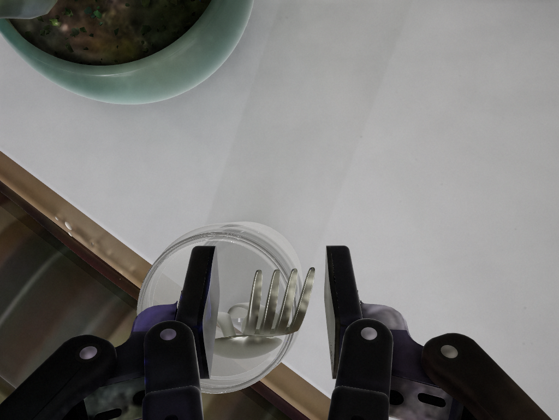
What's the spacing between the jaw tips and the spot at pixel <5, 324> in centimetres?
approx. 32.0 centimeters

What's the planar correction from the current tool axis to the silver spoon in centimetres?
0.9 centimeters to the left / 4.9 centimeters down

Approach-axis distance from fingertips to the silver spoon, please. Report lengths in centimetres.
approx. 1.5 centimeters

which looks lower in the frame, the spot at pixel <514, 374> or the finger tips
the spot at pixel <514, 374>

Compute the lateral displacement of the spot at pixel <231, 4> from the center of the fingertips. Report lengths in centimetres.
2.1 centimeters to the left

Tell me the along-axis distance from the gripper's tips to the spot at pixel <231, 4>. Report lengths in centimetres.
approx. 14.2 centimeters

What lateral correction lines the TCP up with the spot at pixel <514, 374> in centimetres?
15.4 centimeters to the right

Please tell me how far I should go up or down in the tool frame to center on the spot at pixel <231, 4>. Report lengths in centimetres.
5.5 centimeters up

